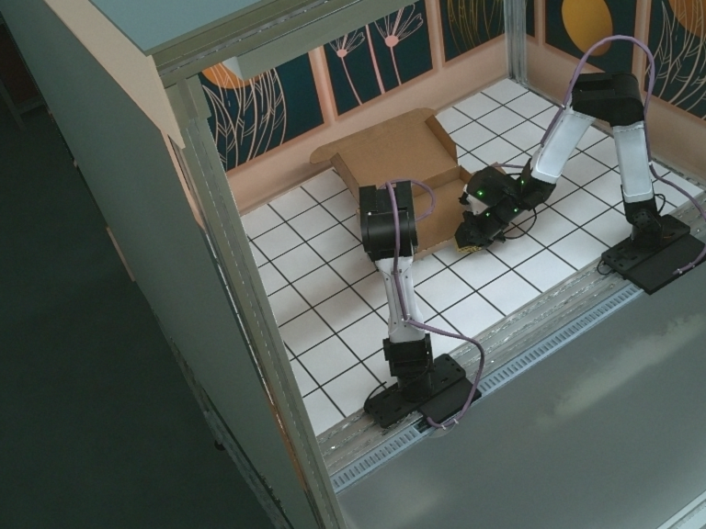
**Distance from camera to the spot at pixel [9, 512] minus distance to the spot at pixel [256, 100]: what is it?
A) 0.52 m B) 0.96 m**
A

**Range to the spot at pixel [210, 213]?
A) 0.37 m B) 1.56 m C) 0.76 m D) 3.24 m**
C

**How far from the spot at pixel [387, 129] is the spot at pixel [377, 29]?
A) 0.07 m B) 0.13 m C) 0.55 m D) 0.27 m**
D

